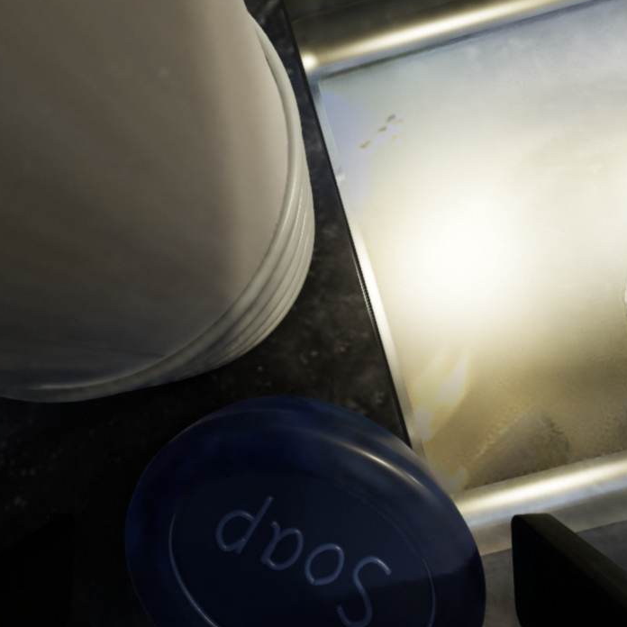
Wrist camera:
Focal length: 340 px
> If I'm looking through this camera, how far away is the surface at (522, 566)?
The camera is 61 mm from the surface at (522, 566).
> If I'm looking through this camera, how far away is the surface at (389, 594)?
The camera is 63 mm from the surface at (389, 594).
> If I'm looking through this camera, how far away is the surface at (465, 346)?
The camera is 236 mm from the surface at (465, 346).
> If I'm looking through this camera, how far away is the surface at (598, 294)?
The camera is 236 mm from the surface at (598, 294).
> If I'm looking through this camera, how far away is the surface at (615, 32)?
The camera is 252 mm from the surface at (615, 32).
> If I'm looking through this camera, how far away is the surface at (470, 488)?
The camera is 224 mm from the surface at (470, 488).
